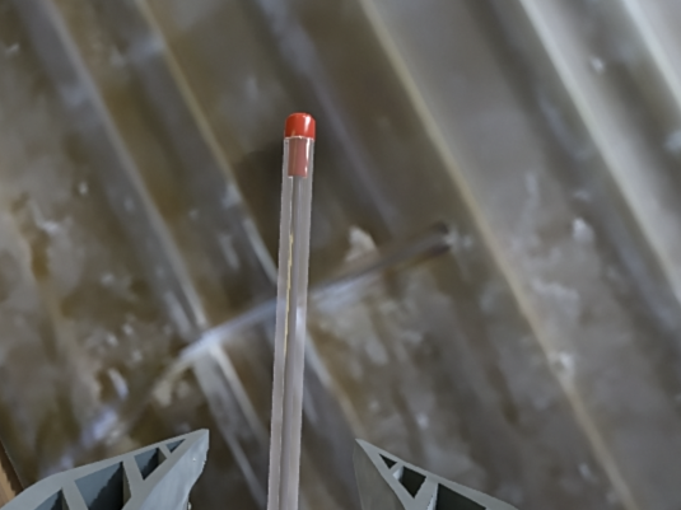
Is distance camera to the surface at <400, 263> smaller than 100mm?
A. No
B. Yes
A
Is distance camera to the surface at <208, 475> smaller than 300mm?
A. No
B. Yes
B
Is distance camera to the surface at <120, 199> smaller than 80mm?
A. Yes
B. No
B
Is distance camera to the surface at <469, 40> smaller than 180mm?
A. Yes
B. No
A
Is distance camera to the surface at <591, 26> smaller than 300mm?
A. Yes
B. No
A
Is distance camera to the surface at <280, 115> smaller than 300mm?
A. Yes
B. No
A
